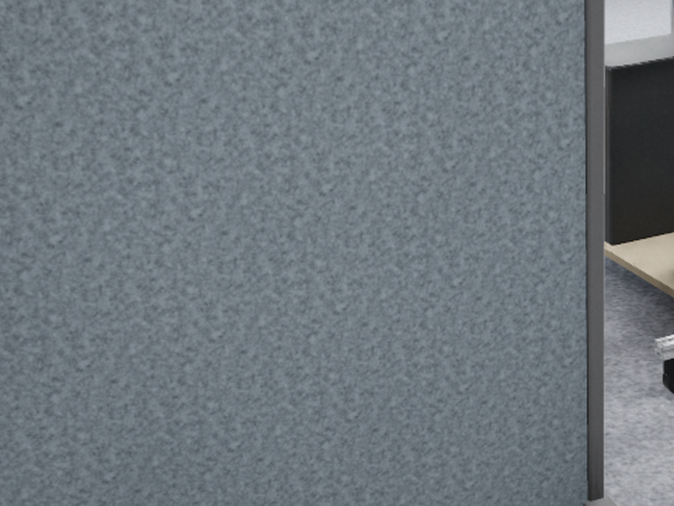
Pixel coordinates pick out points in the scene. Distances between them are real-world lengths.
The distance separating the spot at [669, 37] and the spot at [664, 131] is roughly 0.2m.
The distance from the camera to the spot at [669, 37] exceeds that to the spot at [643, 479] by 0.4m.
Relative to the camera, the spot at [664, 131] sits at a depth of 1.4m.
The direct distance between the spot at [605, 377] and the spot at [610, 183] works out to 0.3m.
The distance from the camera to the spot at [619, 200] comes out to 1.4m.
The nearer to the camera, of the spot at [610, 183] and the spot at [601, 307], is the spot at [601, 307].
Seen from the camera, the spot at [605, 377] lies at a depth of 1.2m.
